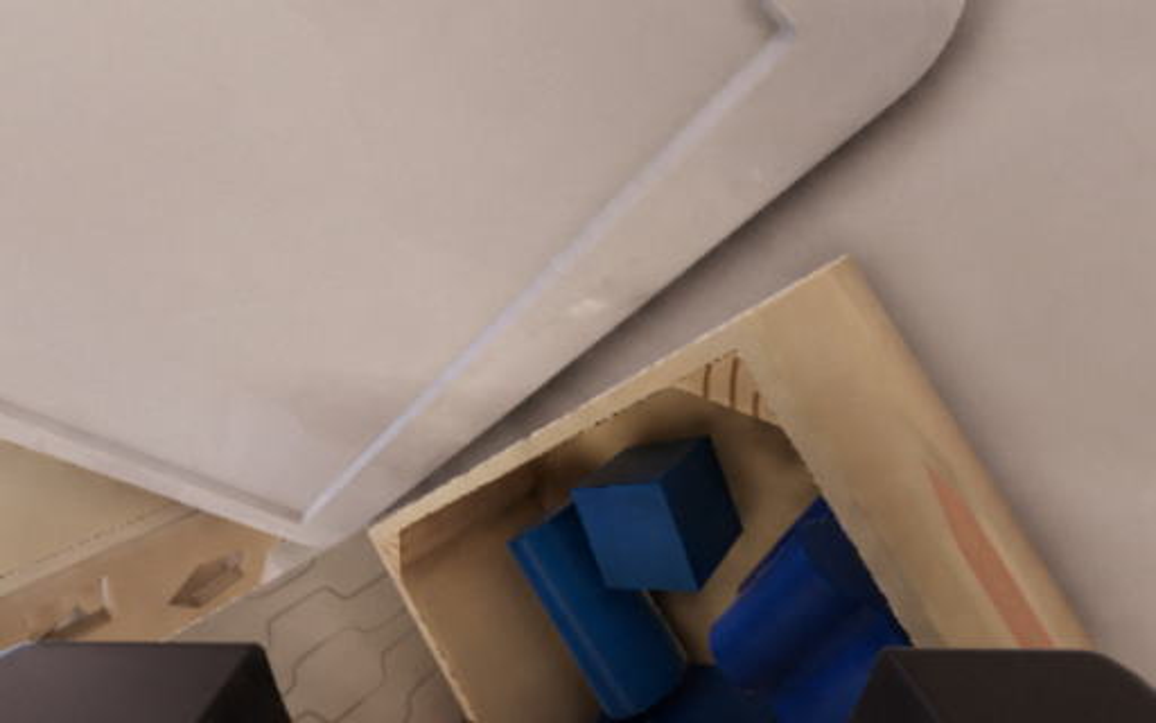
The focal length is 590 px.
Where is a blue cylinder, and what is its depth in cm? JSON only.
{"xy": [608, 622], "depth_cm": 16.5}
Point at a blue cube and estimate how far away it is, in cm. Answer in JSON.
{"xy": [651, 545], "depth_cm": 14.2}
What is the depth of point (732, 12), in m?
0.103
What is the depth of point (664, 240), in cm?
13.3
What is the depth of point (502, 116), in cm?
12.2
